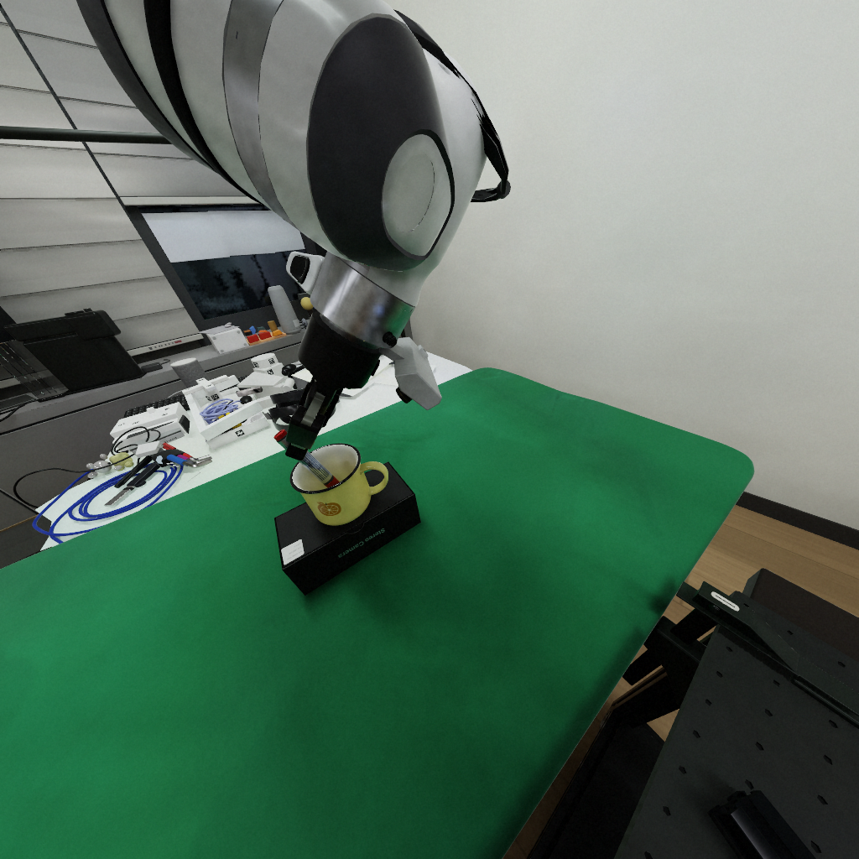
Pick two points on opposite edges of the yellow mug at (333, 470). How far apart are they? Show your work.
Physical size ≈ 11.6 cm
Endpoints: (316, 448), (364, 509)
Size in pixels = √((364 − 316)² + (509 − 448)²) = 78 px
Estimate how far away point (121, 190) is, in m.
1.21
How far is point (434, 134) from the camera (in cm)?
11.8
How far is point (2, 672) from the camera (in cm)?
33.3
